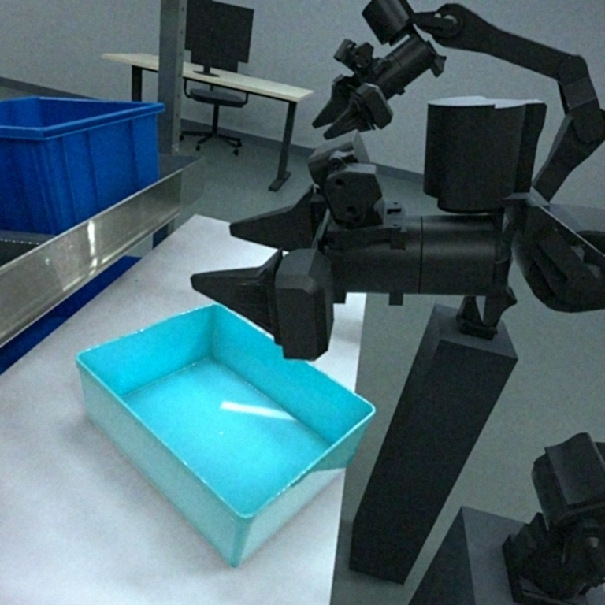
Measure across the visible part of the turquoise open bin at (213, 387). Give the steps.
True size ≈ 31.7 cm
Opposite edges: (148, 325), (312, 497)
Size in pixels = √((312 - 148)² + (497 - 325)²) = 238 px
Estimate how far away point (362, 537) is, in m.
1.124
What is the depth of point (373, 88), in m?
0.677
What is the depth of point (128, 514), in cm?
50.9
